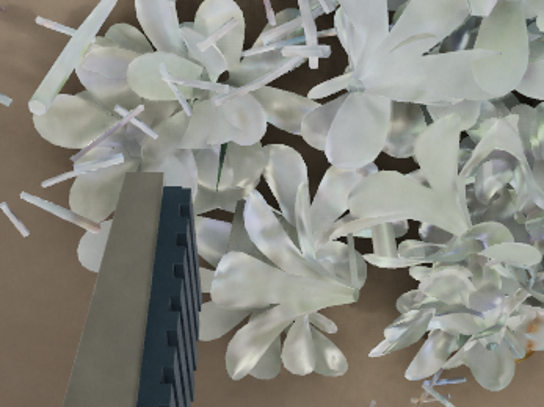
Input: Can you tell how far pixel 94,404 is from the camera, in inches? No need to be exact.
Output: 4 in
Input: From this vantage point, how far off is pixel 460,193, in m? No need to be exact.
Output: 0.17 m
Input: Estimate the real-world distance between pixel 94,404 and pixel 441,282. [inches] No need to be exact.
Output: 4 in
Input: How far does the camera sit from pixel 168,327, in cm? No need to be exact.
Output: 11 cm
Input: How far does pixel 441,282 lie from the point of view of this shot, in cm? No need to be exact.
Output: 19 cm
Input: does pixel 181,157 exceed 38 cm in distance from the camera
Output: no
